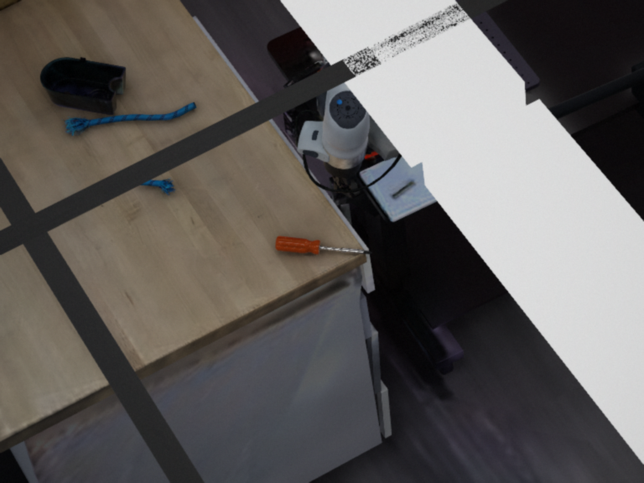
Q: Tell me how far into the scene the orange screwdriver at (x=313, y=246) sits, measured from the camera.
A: 443 centimeters from the camera.
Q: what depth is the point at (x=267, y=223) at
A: Estimated at 450 centimeters.
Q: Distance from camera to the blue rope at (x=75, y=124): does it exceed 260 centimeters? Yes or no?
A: yes
